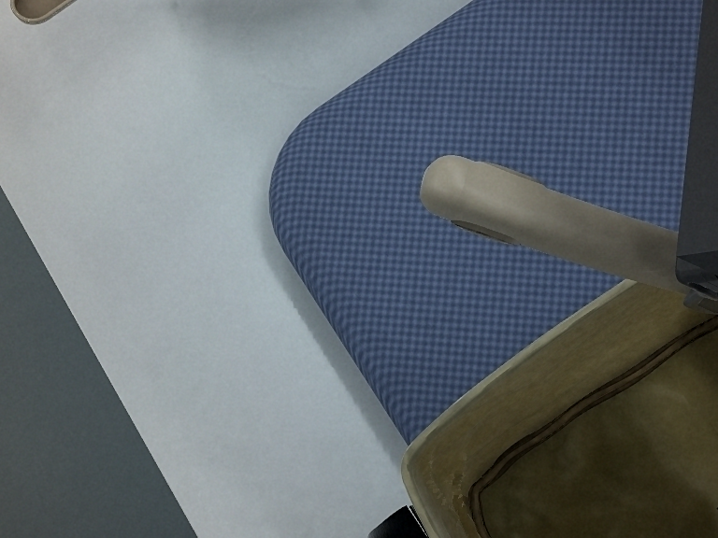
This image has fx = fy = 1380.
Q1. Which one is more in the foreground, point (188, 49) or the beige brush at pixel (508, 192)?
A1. beige brush at pixel (508, 192)

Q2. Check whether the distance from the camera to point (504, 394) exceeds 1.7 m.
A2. no

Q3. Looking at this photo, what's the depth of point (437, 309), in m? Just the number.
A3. 0.890

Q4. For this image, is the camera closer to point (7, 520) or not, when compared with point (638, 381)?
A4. no

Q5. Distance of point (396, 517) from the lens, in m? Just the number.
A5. 0.750

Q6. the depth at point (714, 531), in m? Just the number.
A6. 0.809

